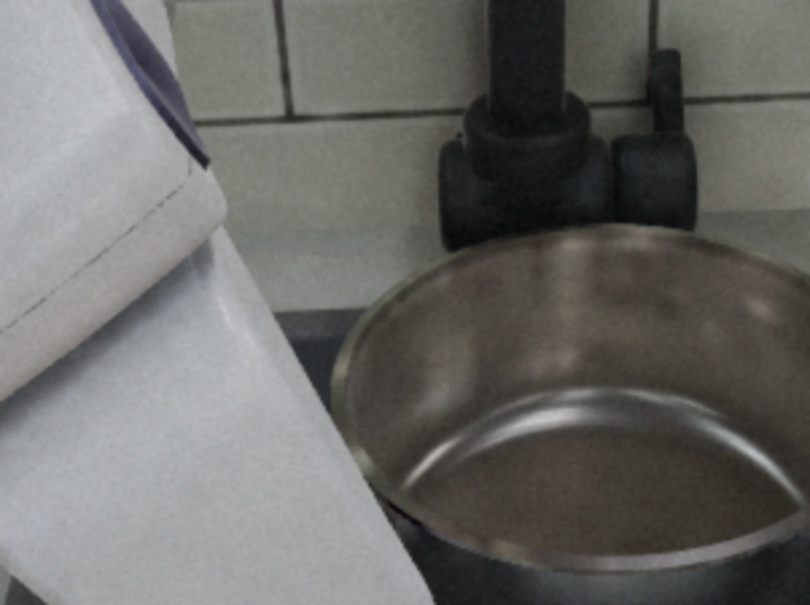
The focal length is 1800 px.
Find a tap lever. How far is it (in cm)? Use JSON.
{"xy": [639, 200], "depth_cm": 46.7}
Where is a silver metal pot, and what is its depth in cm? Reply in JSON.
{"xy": [561, 458], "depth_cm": 45.3}
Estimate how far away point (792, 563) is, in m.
0.360
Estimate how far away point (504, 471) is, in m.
0.450
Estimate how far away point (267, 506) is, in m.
0.252
